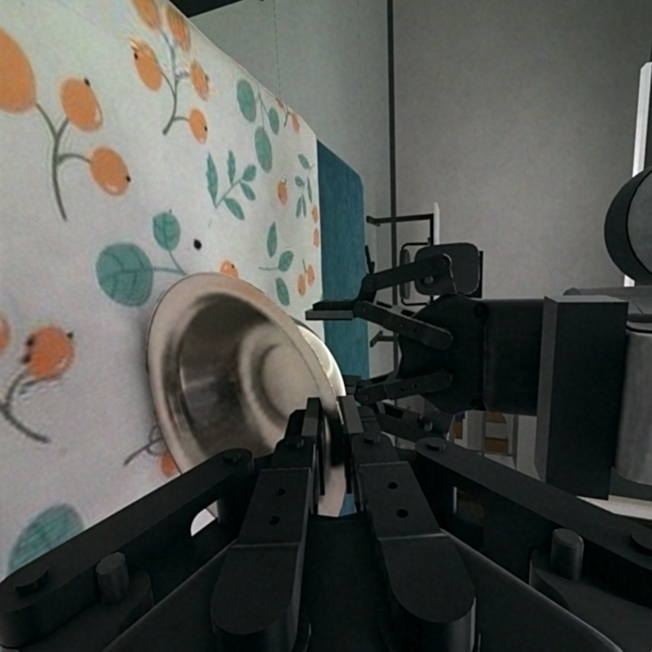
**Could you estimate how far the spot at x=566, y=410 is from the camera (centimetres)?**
16.1 cm

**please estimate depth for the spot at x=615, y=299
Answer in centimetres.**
15.3 cm

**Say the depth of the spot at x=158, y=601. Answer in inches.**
3.2 in

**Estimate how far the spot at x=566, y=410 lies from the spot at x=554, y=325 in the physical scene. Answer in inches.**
1.5 in

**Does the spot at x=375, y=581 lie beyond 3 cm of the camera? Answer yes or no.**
Yes

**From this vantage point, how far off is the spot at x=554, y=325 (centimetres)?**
15.8 cm

